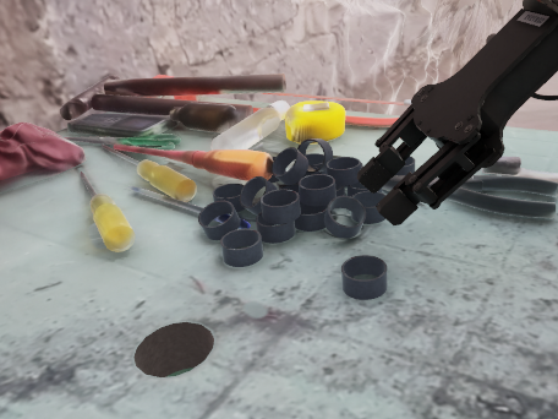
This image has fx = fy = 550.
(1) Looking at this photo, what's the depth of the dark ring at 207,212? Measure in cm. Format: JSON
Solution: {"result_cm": 44.3}
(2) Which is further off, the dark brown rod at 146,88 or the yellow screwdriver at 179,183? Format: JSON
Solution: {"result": "dark brown rod"}
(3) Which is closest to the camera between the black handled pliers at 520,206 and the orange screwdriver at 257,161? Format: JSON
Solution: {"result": "black handled pliers"}
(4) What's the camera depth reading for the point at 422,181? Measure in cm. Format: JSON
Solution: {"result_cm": 31.1}
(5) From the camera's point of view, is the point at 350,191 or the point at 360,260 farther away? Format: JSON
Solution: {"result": "point at 350,191"}
